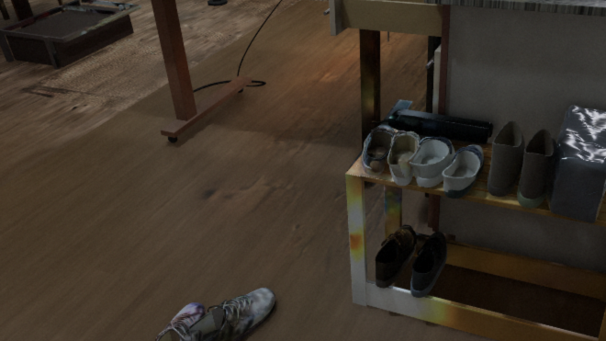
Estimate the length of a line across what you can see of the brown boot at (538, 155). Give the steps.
Physical span ≈ 18.5 cm
Endpoints: (529, 207), (543, 128)
Apparent span = √((543 - 529)² + (207 - 128)²) = 80 px
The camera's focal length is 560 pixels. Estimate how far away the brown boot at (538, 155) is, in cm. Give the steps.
Depth = focal length · physical span / apparent span = 560 · 18.5 / 80 = 129.5 cm
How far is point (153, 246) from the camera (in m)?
1.955
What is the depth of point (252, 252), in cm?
190.9
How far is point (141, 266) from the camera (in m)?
1.873
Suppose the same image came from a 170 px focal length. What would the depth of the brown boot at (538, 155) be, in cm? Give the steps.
Depth = focal length · physical span / apparent span = 170 · 18.5 / 80 = 39.3 cm
